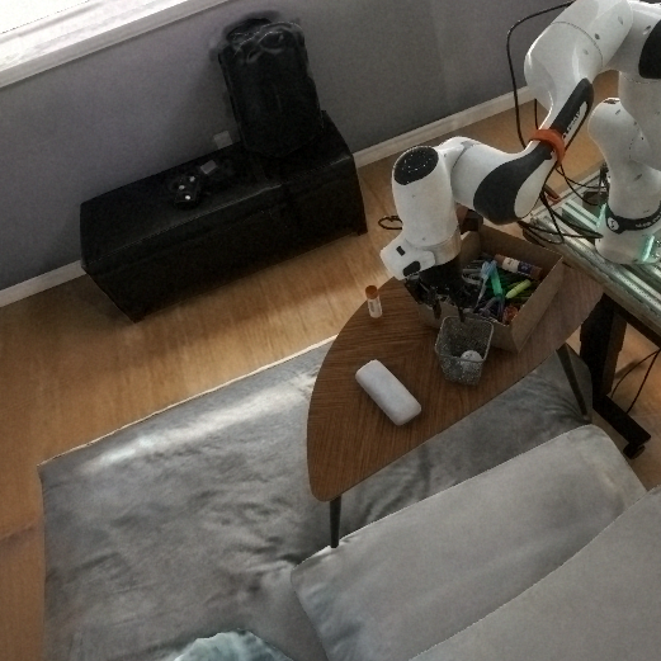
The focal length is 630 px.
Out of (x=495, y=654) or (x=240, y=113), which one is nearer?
(x=495, y=654)

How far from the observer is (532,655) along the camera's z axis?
1.162 metres

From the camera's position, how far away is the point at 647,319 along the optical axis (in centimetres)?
152.5

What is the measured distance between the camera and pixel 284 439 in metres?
1.838

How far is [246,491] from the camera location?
175.7 centimetres

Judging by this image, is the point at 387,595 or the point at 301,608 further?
the point at 301,608

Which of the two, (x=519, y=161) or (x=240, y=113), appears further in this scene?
(x=240, y=113)

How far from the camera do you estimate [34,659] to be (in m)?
2.112

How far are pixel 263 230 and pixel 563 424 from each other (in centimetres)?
153.6

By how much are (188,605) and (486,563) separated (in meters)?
0.757

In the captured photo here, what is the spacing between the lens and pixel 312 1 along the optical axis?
2544 millimetres

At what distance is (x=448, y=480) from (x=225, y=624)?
663 millimetres

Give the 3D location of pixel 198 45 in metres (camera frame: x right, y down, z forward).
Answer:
(-0.535, -1.157, 2.526)

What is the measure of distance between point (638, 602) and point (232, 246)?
6.735 feet

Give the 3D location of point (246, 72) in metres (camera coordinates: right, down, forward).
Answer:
(-0.323, -0.991, 2.402)

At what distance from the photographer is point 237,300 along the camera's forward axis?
2860 mm

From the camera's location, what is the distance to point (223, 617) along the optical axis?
1577 millimetres
